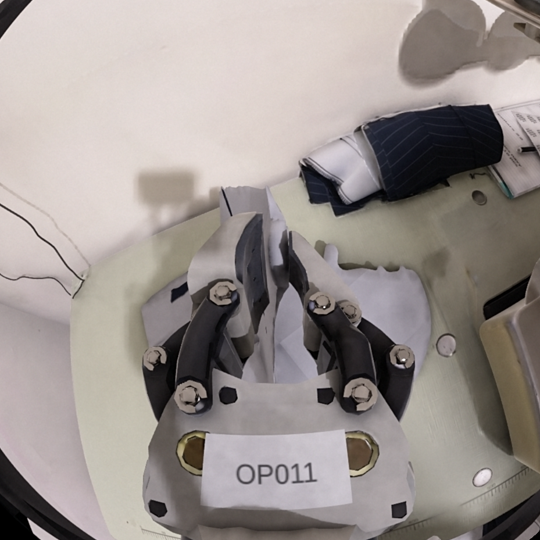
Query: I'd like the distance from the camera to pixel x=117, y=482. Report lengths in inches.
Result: 11.9 in
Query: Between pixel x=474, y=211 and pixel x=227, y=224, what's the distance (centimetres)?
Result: 34.5 cm
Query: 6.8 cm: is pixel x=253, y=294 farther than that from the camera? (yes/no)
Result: yes
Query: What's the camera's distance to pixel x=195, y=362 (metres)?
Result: 0.067 m
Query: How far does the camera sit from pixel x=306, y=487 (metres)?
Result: 0.050 m
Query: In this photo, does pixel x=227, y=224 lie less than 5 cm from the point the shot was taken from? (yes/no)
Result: no
